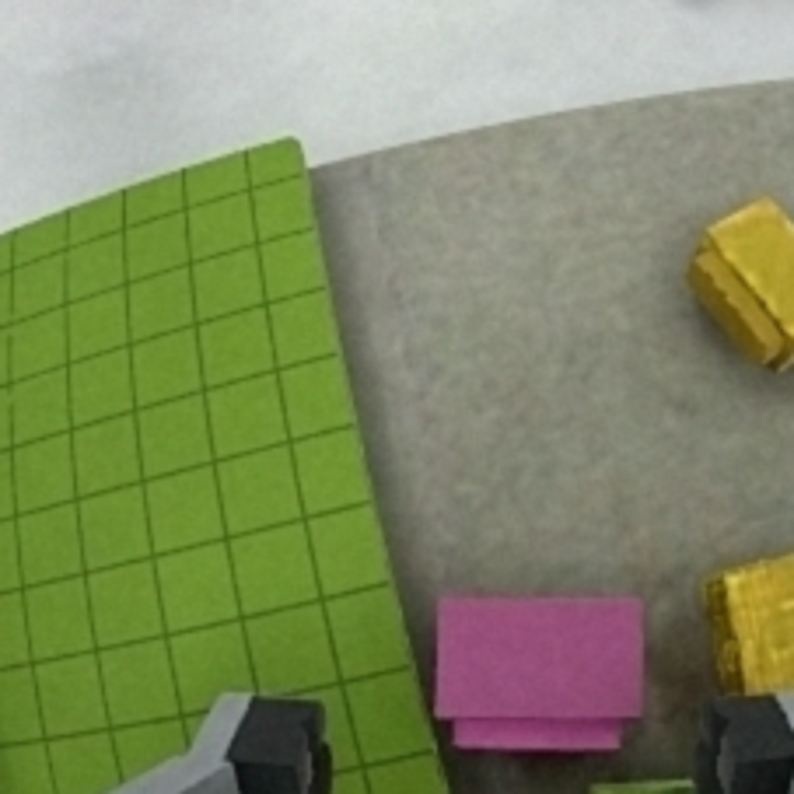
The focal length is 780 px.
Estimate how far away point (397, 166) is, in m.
0.183
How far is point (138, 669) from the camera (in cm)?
13.7
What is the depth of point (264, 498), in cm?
14.8
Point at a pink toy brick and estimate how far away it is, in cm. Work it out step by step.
Location: (501, 648)
Edges: (437, 671), (643, 675)
Size in the image = sqrt((643 - 437)**2 + (675 - 671)**2) = 206 px
Physical size ~ 3.2 cm
Distance from the camera = focal length * physical size / size in the image = 780 * 3.2 / 206 = 12.1 cm
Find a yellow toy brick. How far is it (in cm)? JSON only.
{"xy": [760, 246], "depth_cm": 15.7}
